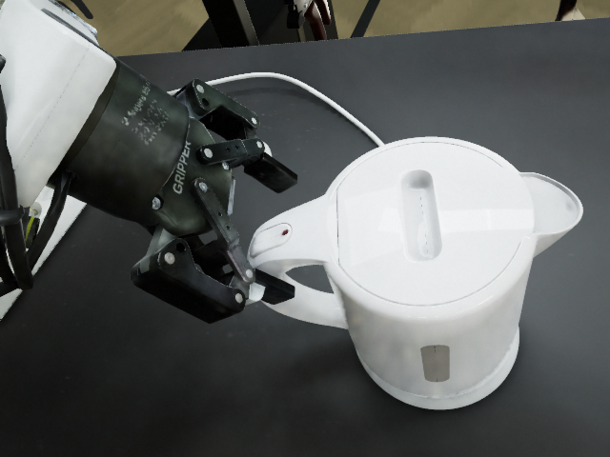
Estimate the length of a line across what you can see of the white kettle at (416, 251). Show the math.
Actual span ≈ 13.4 cm
Edges: (316, 198), (521, 308)
Span in pixels = √((521 - 316)² + (308 - 198)²) = 233 px
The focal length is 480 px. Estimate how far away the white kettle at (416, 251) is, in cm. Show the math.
Distance from the camera = focal length · actual span / span in pixels = 480 · 13.4 / 233 = 27.6 cm
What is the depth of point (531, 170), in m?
0.472
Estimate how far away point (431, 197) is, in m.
0.280
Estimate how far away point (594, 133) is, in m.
0.478
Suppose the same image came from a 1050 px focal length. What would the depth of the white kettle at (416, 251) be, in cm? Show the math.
Distance from the camera = focal length · actual span / span in pixels = 1050 · 13.4 / 233 = 60.4 cm
